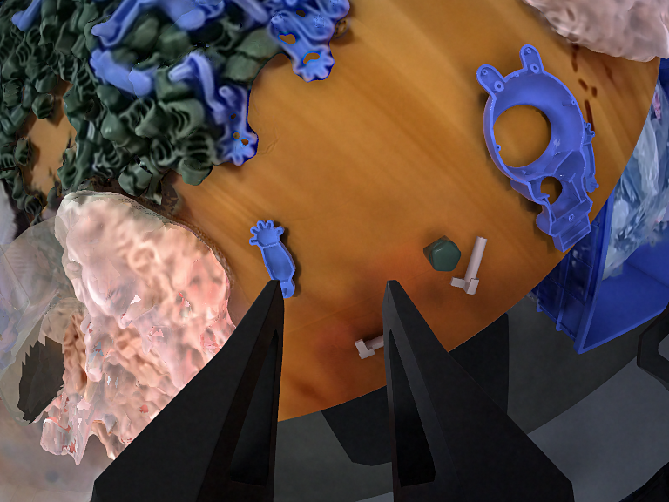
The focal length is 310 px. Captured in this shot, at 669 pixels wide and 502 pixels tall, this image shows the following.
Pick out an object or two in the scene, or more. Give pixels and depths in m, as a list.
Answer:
- pale peg (469,284): 0.162 m
- blue toy body shell (560,104): 0.122 m

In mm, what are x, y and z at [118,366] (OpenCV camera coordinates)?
(-135, 72, 151)

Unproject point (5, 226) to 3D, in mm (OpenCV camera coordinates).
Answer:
(-239, -18, 133)

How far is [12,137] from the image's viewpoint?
13.0 cm

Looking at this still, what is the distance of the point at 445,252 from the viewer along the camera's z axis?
0.484 feet

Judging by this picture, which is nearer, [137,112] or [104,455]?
[137,112]

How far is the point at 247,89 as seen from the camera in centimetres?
13.3

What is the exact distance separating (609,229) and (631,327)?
404 millimetres

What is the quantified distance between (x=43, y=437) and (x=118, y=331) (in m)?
0.091

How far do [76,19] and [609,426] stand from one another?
84.80 inches

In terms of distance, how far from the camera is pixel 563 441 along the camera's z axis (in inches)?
44.92

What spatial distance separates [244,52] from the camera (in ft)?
0.380

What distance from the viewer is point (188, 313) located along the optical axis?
14.4 centimetres

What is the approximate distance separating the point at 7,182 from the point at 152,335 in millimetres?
187

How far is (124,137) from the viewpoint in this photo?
12.2cm

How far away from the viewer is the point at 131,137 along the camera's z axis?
12.5 centimetres

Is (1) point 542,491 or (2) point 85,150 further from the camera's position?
(2) point 85,150
